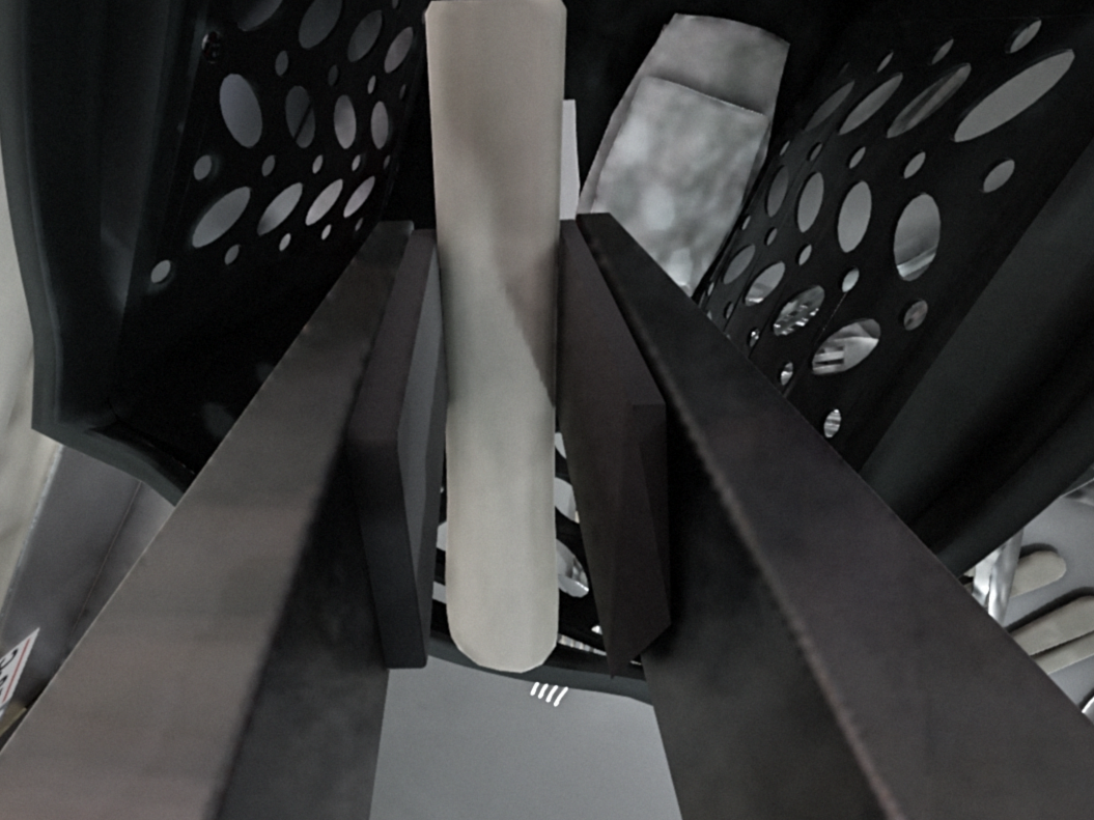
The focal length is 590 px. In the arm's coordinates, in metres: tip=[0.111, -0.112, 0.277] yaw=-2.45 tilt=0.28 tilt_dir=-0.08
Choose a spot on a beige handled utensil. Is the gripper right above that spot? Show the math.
Beige handled utensil: pixel (1055, 656)
Where the gripper would land: (581, 191)
Error right in the image ≈ 0.262 m
Error up in the image ≈ -0.259 m
Image right, in the arm's axes = (cos(yaw), sin(yaw)) = (cos(-2.45), sin(-2.45)) = (-0.770, -0.638)
Image up, in the arm's axes = (-sin(yaw), cos(yaw)) = (0.638, -0.770)
Move = error right * image right + error up * image up = 0.262 * (-0.770, -0.638) + (-0.259) * (0.638, -0.770) = (-0.367, 0.032) m
Target = tip + move = (0.111, -0.112) + (-0.367, 0.032) = (-0.256, -0.080) m
Distance to move = sqrt((-0.367)^2 + 0.032^2) = 0.368 m
Lined up (within 0.02 m)? 0.368 >= 0.02, so no
